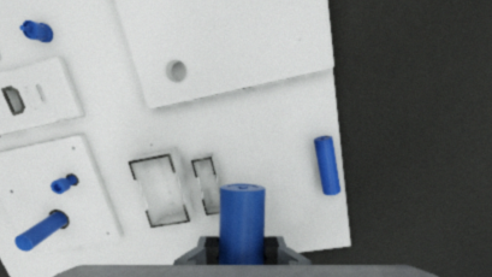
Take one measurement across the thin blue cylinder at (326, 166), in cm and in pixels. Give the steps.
Actual size ≈ 5.1 cm
Opposite edges: (322, 136), (331, 194)
Size in pixels = sqrt((331 - 322)^2 + (194 - 136)^2) = 59 px
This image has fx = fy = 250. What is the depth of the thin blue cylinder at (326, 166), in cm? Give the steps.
Depth = focal length * actual size / size in pixels = 250 * 5.1 / 59 = 21.6 cm
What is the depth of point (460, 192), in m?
0.226
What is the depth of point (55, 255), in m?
0.279
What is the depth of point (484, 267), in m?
0.246
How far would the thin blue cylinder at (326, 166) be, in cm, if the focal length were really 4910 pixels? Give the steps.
Depth = focal length * actual size / size in pixels = 4910 * 5.1 / 59 = 424.4 cm
